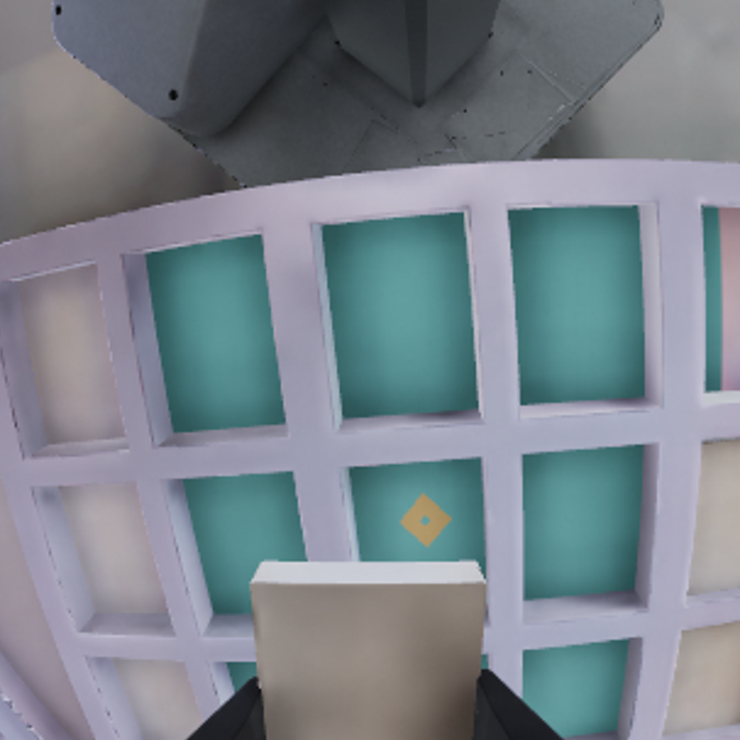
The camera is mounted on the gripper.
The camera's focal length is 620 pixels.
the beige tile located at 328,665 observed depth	93 mm
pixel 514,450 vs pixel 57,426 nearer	pixel 514,450
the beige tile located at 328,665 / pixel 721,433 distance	130 mm
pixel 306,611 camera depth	92 mm
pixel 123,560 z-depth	197 mm
